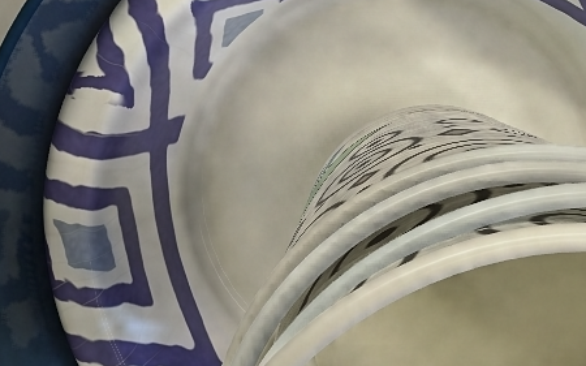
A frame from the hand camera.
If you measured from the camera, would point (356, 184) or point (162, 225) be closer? point (356, 184)
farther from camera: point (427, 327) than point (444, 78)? no
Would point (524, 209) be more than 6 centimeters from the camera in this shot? yes
